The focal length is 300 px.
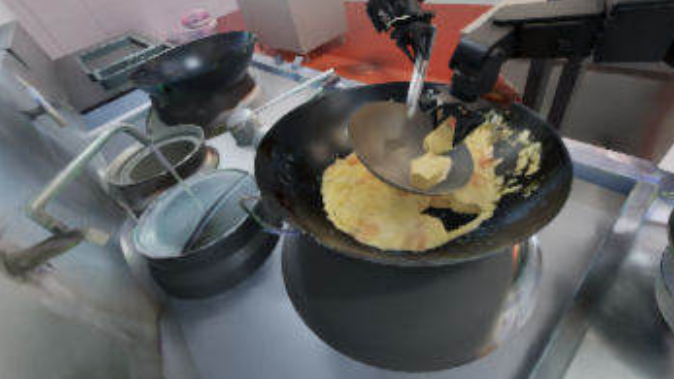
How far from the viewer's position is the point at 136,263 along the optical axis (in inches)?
29.82

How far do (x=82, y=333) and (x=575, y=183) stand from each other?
1042mm

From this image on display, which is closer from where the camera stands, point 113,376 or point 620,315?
point 113,376

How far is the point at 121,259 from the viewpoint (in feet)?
2.323

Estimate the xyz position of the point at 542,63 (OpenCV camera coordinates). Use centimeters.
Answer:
(66.1, -40.5, 93.3)

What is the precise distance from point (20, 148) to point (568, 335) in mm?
1214

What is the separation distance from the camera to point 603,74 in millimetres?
1153

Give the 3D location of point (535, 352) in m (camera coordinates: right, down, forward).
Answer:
(0.345, 0.282, 0.515)

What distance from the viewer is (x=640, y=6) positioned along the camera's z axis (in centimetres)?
37.5

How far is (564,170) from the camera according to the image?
486mm

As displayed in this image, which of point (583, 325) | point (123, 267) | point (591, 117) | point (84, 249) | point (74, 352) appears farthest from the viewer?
point (591, 117)

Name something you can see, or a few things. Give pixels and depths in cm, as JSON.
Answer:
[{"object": "round grey metal container", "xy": [206, 271], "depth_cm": 70.9}, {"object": "black wok", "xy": [313, 133], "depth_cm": 77.1}]

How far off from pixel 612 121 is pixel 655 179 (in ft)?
2.609

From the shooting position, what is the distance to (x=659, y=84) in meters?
1.055

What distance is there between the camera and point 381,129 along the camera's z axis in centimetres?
68.6

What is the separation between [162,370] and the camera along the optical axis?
1.730 ft

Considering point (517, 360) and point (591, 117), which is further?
point (591, 117)

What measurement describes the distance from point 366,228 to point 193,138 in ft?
2.900
